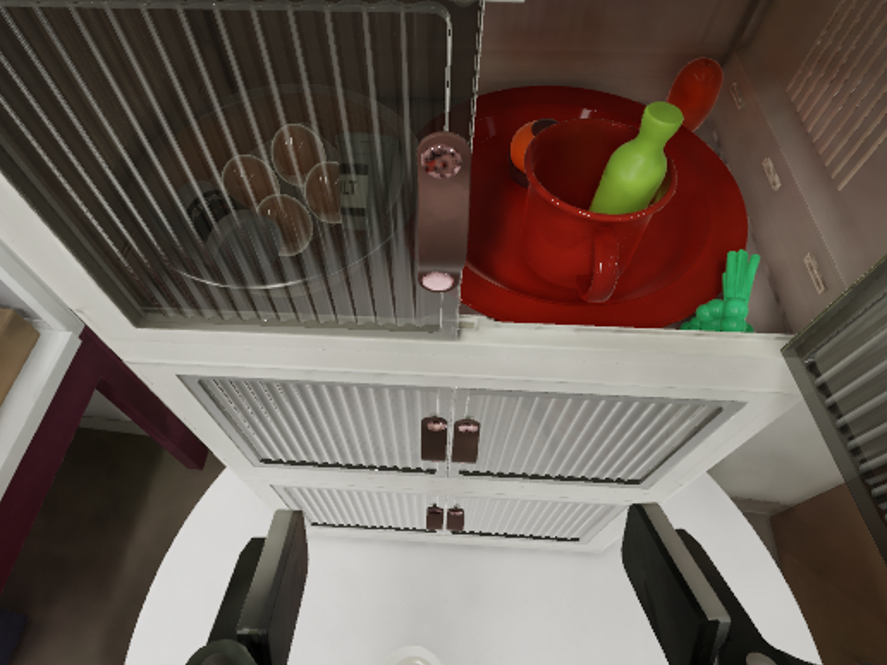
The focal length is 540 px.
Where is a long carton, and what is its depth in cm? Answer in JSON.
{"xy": [12, 334], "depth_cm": 93.2}
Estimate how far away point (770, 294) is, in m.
0.381
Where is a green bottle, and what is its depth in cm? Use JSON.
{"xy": [631, 181], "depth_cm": 31.7}
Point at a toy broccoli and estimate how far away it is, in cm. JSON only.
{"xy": [729, 317], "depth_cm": 32.3}
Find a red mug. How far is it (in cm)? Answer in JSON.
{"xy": [569, 169], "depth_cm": 38.7}
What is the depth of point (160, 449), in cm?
165.5
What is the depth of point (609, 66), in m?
0.476
